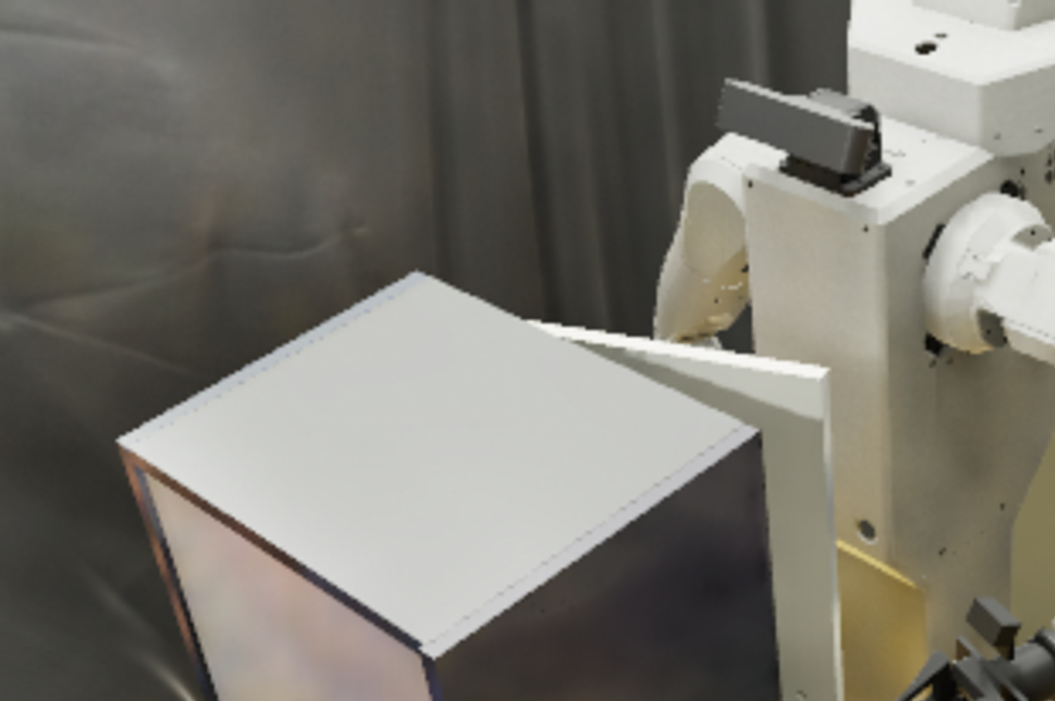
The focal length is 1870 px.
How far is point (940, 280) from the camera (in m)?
1.80
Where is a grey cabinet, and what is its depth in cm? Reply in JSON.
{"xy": [580, 552], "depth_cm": 125.3}
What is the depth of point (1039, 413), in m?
2.06
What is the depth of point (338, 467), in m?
1.37
